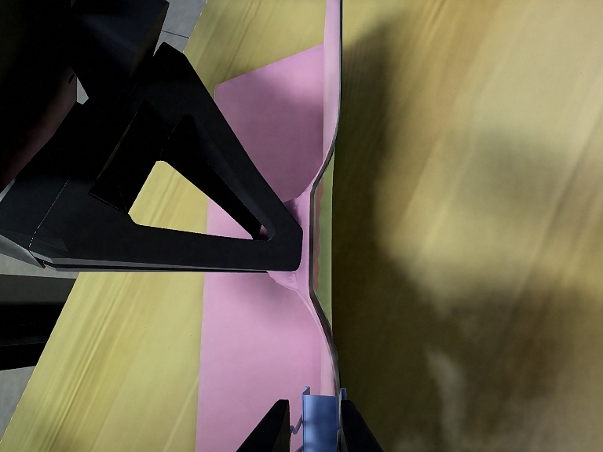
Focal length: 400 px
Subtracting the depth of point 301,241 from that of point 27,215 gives -0.054 m.
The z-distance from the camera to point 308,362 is 0.247 m.
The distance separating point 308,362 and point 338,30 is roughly 0.185 m.
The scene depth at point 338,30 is 0.168 m.
